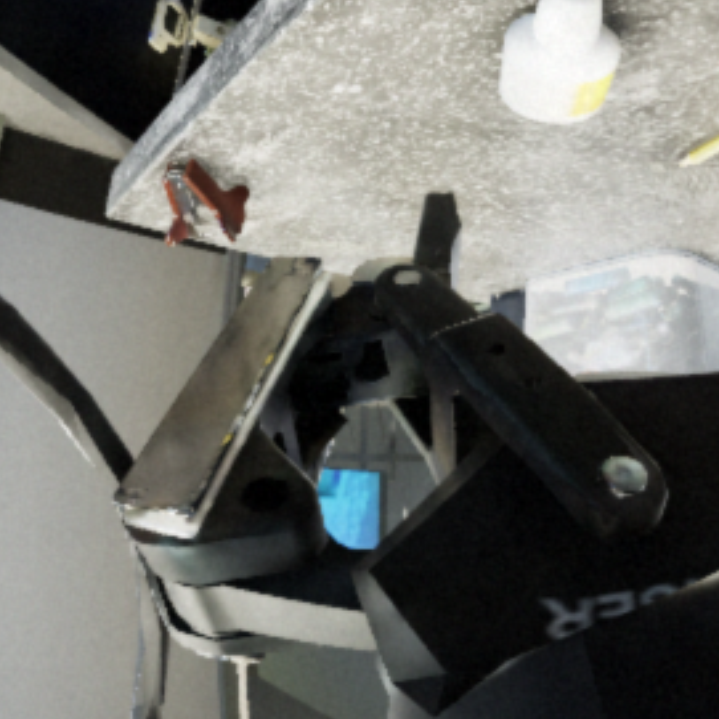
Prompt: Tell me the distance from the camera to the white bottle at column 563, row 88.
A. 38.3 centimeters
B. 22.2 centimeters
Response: B. 22.2 centimeters

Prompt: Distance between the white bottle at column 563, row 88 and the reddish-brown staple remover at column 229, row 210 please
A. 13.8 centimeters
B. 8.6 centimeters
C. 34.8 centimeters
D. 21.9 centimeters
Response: D. 21.9 centimeters

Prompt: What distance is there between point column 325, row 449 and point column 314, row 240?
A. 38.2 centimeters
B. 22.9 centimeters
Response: A. 38.2 centimeters

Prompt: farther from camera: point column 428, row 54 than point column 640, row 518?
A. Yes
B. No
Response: A. Yes

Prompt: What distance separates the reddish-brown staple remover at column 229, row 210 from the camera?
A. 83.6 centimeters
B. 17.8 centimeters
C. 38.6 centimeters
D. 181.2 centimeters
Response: C. 38.6 centimeters

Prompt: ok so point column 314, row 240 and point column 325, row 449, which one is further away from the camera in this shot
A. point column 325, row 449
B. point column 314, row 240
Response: B. point column 314, row 240

